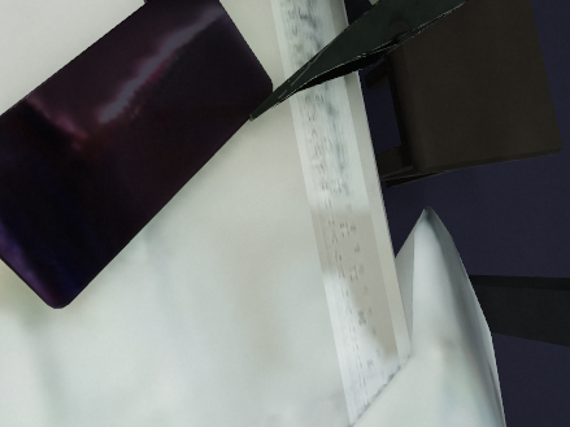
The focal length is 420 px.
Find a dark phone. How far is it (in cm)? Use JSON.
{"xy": [117, 160], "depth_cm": 18.0}
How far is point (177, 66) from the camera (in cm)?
19.3
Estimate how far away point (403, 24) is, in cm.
15.7
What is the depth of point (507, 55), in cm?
72.2
